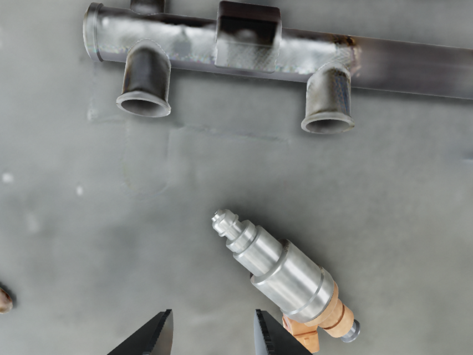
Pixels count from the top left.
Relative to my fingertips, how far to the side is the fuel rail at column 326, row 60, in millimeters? right 37 mm
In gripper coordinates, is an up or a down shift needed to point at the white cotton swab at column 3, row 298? down
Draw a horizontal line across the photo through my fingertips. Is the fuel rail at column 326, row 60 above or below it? above
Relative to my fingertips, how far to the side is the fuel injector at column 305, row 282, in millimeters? right 33 mm
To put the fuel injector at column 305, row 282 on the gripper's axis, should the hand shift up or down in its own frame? down
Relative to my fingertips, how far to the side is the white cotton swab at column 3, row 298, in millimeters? left 89 mm
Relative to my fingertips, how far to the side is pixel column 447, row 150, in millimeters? right 98 mm
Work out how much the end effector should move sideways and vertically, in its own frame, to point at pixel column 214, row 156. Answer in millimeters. left 1 mm, up 31 mm
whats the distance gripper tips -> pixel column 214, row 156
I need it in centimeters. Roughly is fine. 8 cm
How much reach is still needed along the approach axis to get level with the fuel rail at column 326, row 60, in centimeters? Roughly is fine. 5 cm
